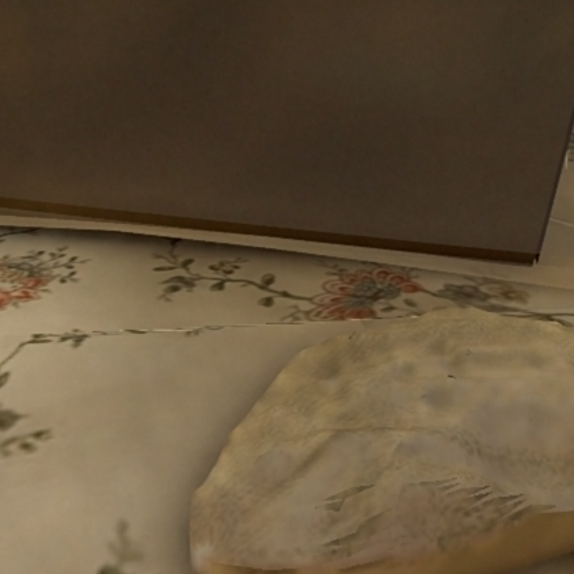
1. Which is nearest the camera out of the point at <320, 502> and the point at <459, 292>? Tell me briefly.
the point at <320, 502>
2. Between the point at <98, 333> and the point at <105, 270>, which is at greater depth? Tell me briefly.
The point at <105, 270> is more distant.
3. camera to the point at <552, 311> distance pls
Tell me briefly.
I'd estimate 262 mm.
